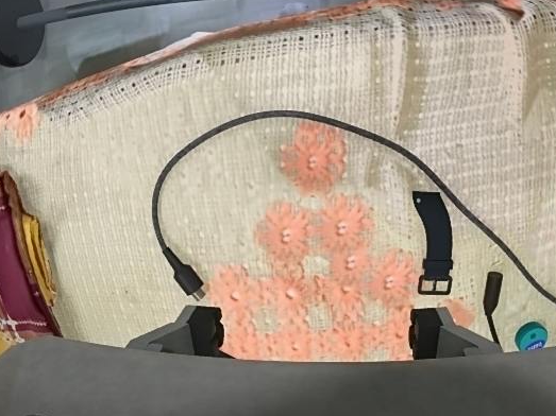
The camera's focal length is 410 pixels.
Prompt: Please say if the spot at [421, 218] is on the left or right of the tool.
Response: Right.

Prompt: Along the tool's pointing axis, how far past the tip is the long grey braided cable seen at [186, 276]? Give it in centimeters.
Response: ~13.7 centimeters.

Prompt: What's the left/right, up/down, in/out move that gets the jaws onto the spot at [36, 313]? Give it in centimeters.
Response: 27.4 centimeters to the left, 9.2 centimeters down, 12.4 centimeters forward.

Prompt: How far should you strafe to line up with the long grey braided cable seen at [186, 276]? Give it in centimeters.
Response: 11.0 centimeters to the left.

Prompt: Along the viewing direction, how far away is the spot at [421, 218]? Give it in centimeters.
Response: ~30.9 centimeters.

